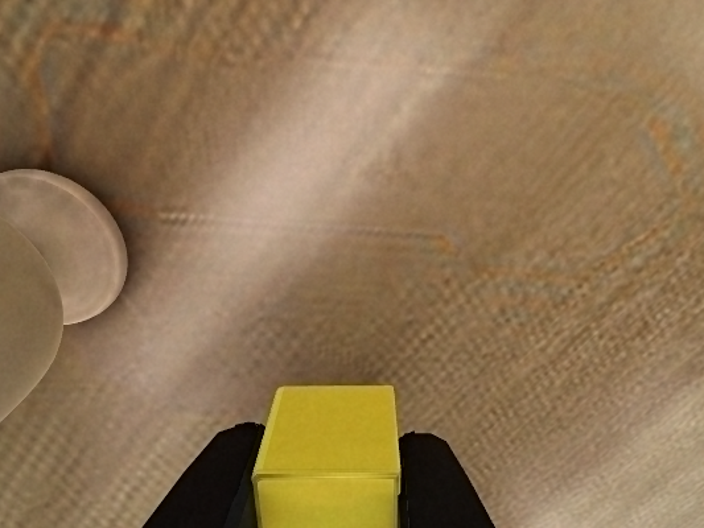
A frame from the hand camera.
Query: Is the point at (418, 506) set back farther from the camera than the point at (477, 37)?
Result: No.
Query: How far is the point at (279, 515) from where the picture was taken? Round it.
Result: The camera is separated from the point at (279, 515) by 4 inches.
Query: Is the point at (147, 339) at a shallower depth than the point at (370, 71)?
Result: No.
